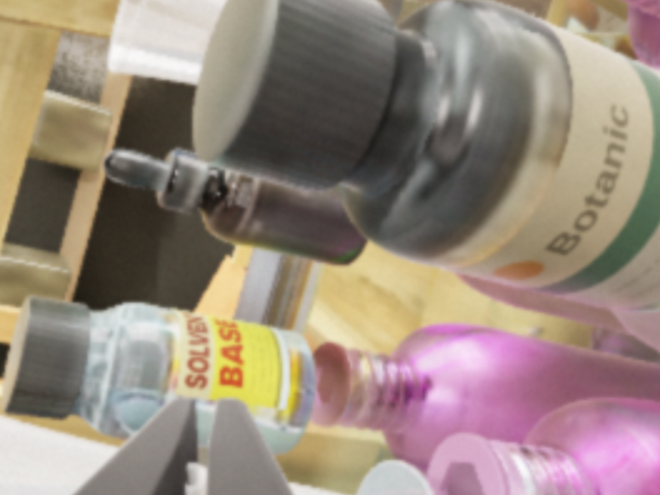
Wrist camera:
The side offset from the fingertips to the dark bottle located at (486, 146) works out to 43 mm right.
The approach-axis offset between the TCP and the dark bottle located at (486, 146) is 38 mm.
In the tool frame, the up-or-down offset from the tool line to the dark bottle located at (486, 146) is 27 mm up.
